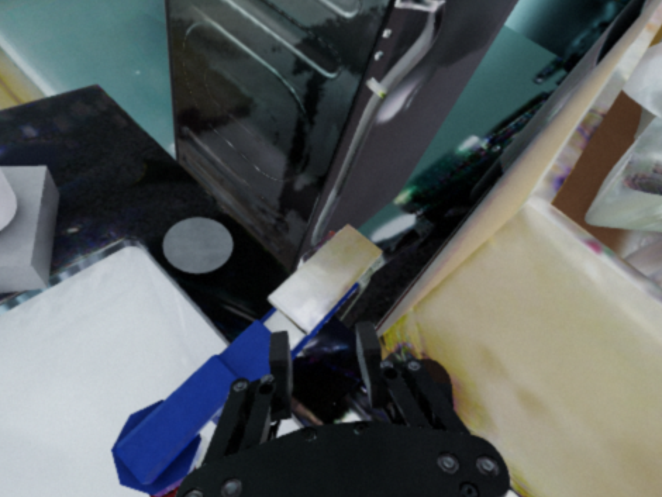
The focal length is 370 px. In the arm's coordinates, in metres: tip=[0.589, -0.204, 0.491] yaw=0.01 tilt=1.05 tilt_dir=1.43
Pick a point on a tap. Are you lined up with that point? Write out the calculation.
Tap: at (335, 272)
Going straight down, the gripper lands at: (244, 454)
Gap right in the picture ≈ 0.039 m
Gap up in the picture ≈ 0.083 m
Picture right, in the arm's axes = (cos(yaw), sin(yaw)) = (cos(0.01), sin(0.01)) = (1.000, 0.010)
Picture up, in the arm's axes = (-sin(yaw), cos(yaw)) = (-0.010, 1.000)
Move = gap right × picture right + gap up × picture up = 0.039 × (1.000, 0.010) + 0.083 × (-0.010, 1.000) = (0.038, 0.083) m
New position = tip + move = (0.589, -0.204) + (0.038, 0.083) = (0.627, -0.121) m
Distance to move = √(0.038² + 0.083²) = 0.091 m
Lined up (within 0.02 m)? 0.091 ≥ 0.02, so no
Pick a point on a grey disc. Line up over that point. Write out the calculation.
Grey disc: at (196, 255)
Going straight down, the gripper lands at: (244, 454)
Gap right in the picture ≈ -0.072 m
Gap up in the picture ≈ 0.175 m
Picture right, in the arm's axes = (cos(yaw), sin(yaw)) = (cos(0.01), sin(0.01)) = (1.000, 0.010)
Picture up, in the arm's axes = (-sin(yaw), cos(yaw)) = (-0.010, 1.000)
Move = gap right × picture right + gap up × picture up = -0.072 × (1.000, 0.010) + 0.175 × (-0.010, 1.000) = (-0.074, 0.174) m
New position = tip + move = (0.589, -0.204) + (-0.074, 0.174) = (0.515, -0.030) m
Distance to move = √((-0.074)² + 0.174²) = 0.189 m
Lined up before moving (within 0.02 m)? 0.189 ≥ 0.02, so no
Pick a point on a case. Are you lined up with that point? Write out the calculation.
Case: at (11, 255)
Going straight down, the gripper lands at: (244, 454)
Gap right in the picture ≈ -0.235 m
Gap up in the picture ≈ 0.156 m
Picture right, in the arm's axes = (cos(yaw), sin(yaw)) = (cos(0.01), sin(0.01)) = (1.000, 0.010)
Picture up, in the arm's axes = (-sin(yaw), cos(yaw)) = (-0.010, 1.000)
Move = gap right × picture right + gap up × picture up = -0.235 × (1.000, 0.010) + 0.156 × (-0.010, 1.000) = (-0.237, 0.154) m
New position = tip + move = (0.589, -0.204) + (-0.237, 0.154) = (0.352, -0.050) m
Distance to move = √((-0.237)² + 0.154²) = 0.283 m
Lined up (within 0.02 m)? 0.283 ≥ 0.02, so no
